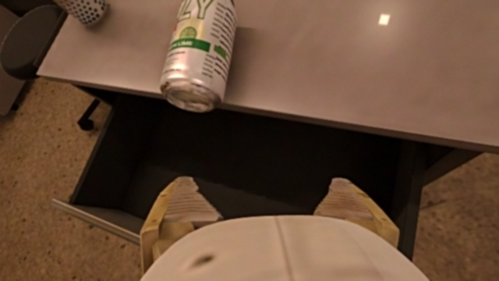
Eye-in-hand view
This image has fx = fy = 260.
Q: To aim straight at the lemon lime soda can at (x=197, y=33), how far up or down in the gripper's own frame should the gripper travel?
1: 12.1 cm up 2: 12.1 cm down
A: 1
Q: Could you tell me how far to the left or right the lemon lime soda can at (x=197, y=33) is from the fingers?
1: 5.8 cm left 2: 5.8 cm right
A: 1
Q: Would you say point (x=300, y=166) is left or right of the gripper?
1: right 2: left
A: 1
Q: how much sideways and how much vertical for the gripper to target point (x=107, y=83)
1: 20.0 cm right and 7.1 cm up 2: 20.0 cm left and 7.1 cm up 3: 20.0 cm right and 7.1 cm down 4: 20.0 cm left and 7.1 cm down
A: 2
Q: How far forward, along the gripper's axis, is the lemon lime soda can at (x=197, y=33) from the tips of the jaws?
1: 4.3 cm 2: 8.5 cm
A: 2
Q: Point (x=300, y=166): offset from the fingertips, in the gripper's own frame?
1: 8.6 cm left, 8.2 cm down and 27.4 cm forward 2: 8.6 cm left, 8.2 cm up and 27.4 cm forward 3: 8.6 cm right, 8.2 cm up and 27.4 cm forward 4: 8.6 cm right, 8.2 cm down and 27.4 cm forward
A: 4
